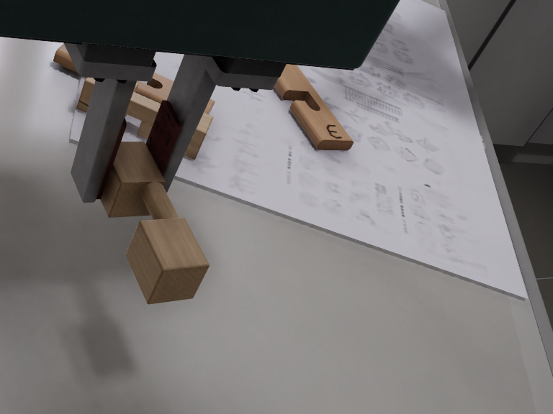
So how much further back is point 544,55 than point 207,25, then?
163.4 centimetres.

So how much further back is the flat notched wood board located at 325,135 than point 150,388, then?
17.9 centimetres.

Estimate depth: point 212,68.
27.6 centimetres.

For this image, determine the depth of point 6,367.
28.8 centimetres.

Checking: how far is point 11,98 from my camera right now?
40.5 centimetres.

